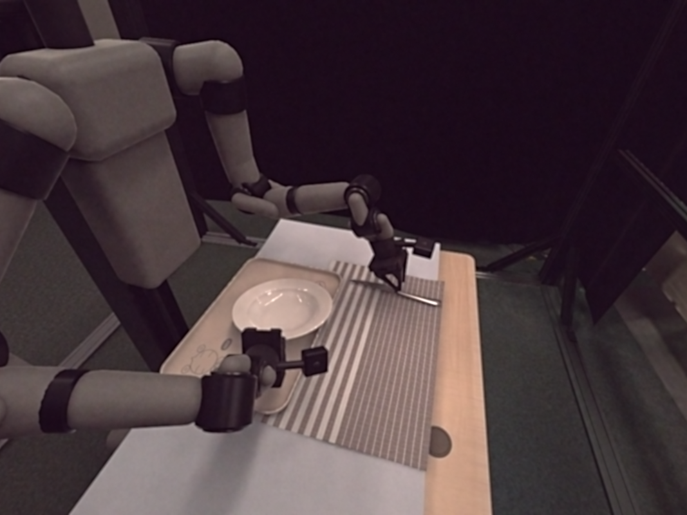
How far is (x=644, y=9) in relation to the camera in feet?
4.285

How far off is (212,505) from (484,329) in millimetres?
1352

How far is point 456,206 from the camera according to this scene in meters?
1.947

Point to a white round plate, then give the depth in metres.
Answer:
[261, 308], 0.766 metres

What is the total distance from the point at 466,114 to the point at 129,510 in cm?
180.0

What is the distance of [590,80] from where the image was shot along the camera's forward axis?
1.481 m

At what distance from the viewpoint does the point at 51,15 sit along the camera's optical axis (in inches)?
17.96

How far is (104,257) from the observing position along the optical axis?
73.1cm

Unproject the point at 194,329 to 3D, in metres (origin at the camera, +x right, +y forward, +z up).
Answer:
(-0.316, 0.737, -0.154)

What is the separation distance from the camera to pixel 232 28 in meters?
1.722

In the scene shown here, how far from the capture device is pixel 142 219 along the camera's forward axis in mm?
627

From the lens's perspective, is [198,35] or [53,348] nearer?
[53,348]

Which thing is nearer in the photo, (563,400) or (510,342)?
(563,400)

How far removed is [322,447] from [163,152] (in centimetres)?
59.4

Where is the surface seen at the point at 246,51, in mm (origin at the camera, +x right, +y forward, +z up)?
(-496, 1781, 1064)

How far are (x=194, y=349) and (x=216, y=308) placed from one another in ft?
0.370

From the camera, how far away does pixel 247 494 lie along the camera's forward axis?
0.515 meters

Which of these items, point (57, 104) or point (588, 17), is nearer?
point (57, 104)
